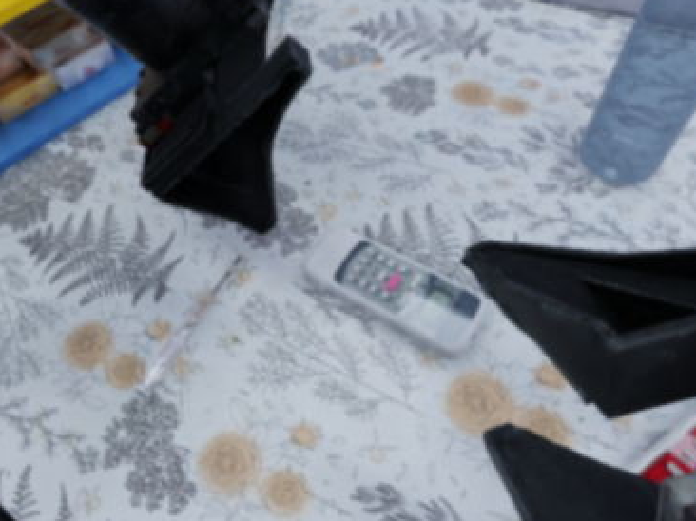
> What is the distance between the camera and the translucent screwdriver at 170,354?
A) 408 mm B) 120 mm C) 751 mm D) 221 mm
A)
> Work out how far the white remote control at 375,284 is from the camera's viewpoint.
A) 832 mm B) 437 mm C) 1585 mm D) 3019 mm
B)
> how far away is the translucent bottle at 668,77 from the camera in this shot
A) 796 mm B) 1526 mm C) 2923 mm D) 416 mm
D)
